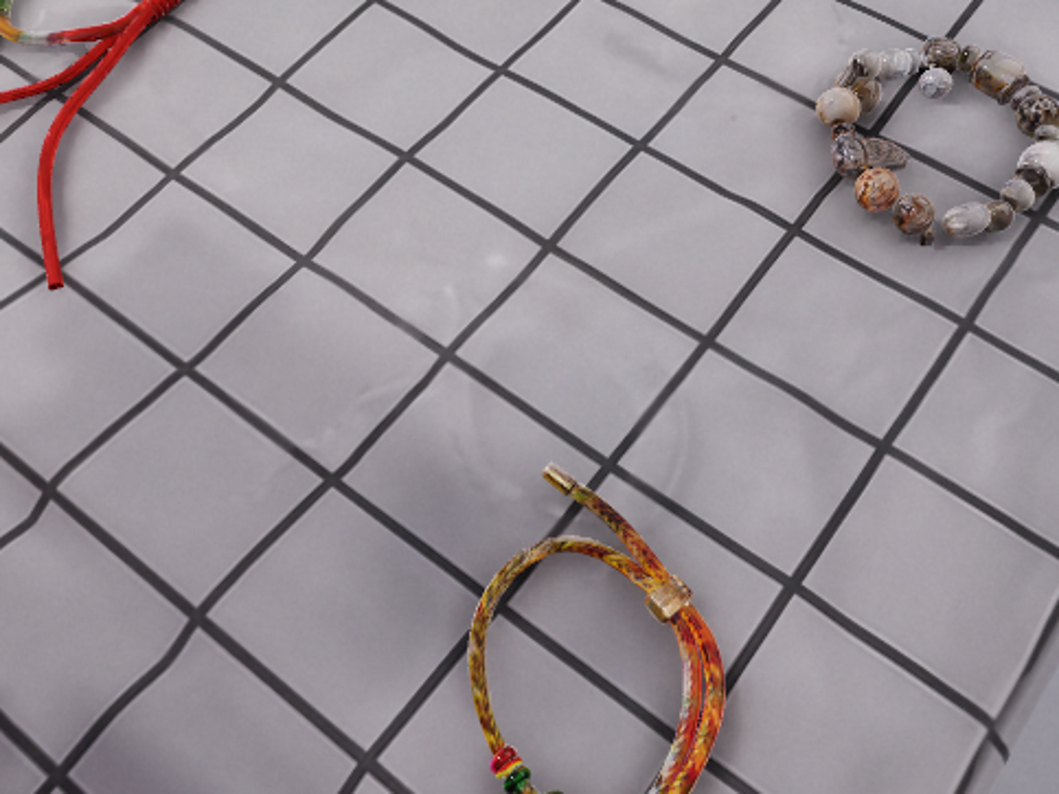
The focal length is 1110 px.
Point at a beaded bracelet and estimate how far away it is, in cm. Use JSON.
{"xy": [1040, 159], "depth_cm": 27.1}
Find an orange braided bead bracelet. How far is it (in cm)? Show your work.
Location: (674, 784)
Endpoints: (486, 589), (690, 792)
Span in the image = √((690 − 486)² + (792 − 589)²) = 288 px
Real span ≈ 5.5 cm
Depth = focal length × real span / span in the image = 1110 × 5.5 / 288 = 21.2 cm
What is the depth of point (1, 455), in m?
0.245
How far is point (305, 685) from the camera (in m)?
0.218
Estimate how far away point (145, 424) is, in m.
0.248
